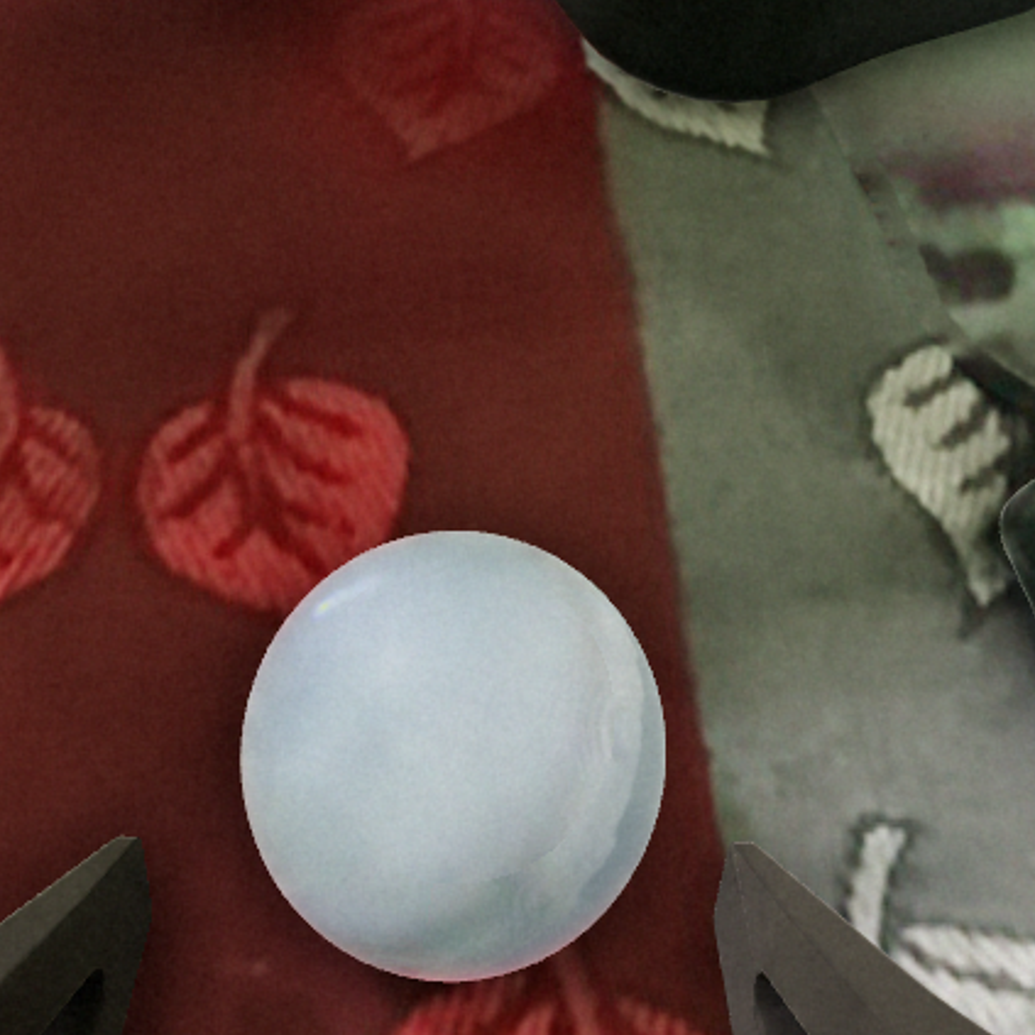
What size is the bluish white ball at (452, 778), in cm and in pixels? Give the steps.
Actual span ≈ 5.5 cm
Edge pixels: (452, 531), (452, 981)
Apparent span = 981 - 531 = 450 px
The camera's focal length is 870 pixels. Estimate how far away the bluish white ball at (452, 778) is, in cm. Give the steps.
Distance from the camera = focal length * actual span / apparent span = 870 * 5.5 / 450 = 10.6 cm
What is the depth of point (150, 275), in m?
0.171
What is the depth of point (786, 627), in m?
0.152
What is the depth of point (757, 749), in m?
0.144
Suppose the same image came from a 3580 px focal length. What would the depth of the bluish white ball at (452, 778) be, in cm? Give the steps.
Distance from the camera = focal length * actual span / apparent span = 3580 * 5.5 / 450 = 43.8 cm
